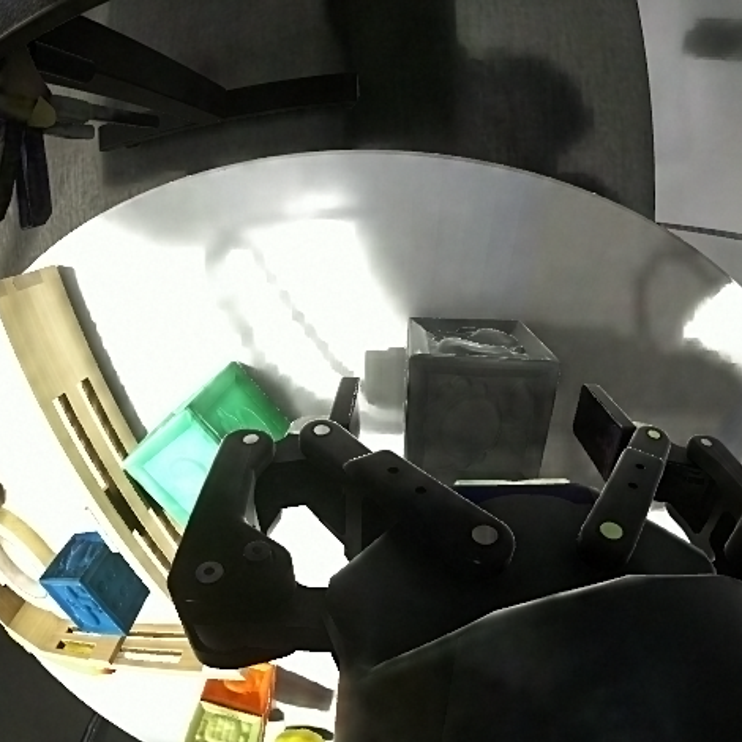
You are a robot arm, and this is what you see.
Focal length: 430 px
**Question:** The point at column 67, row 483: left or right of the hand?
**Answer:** left

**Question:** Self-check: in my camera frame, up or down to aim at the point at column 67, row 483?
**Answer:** down

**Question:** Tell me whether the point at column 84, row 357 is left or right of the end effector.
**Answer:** left

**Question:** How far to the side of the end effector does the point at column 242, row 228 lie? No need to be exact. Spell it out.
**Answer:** ten centimetres to the left

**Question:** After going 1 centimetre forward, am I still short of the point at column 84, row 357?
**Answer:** yep

